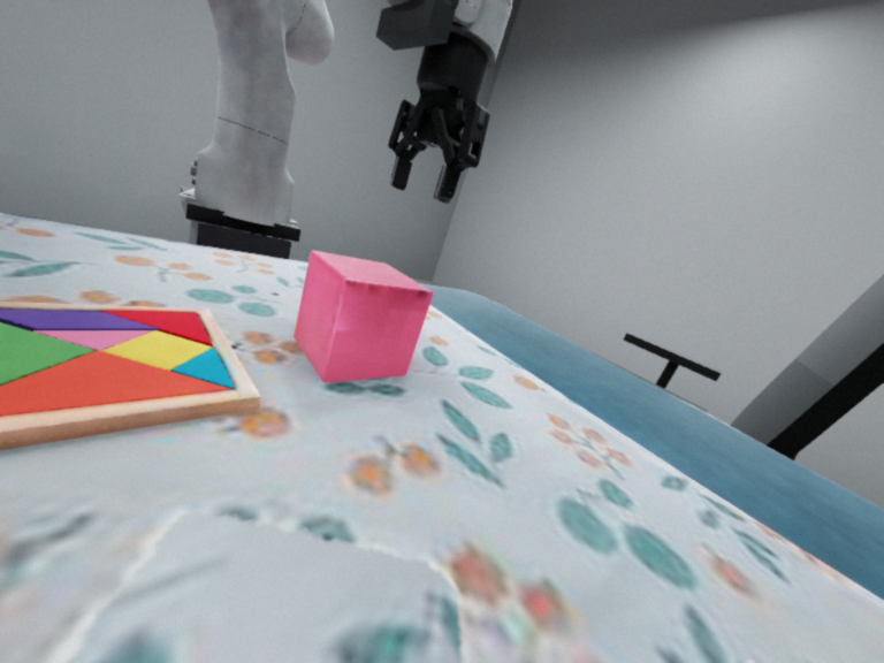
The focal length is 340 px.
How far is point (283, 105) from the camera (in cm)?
54.6
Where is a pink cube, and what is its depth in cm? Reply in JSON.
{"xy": [382, 336], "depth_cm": 23.4}
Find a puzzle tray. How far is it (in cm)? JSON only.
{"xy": [88, 418], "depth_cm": 13.3}
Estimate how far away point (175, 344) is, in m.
0.20
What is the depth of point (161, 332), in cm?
20.3
